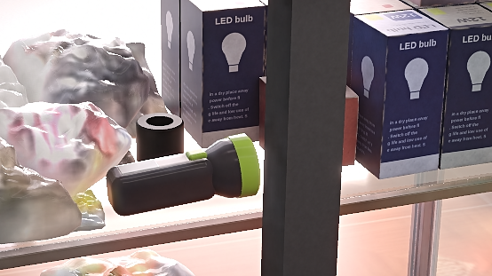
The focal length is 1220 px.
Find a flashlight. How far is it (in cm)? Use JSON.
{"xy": [221, 167], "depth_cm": 121.1}
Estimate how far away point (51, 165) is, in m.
1.159
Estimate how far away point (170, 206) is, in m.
1.209
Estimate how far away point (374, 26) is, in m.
1.273
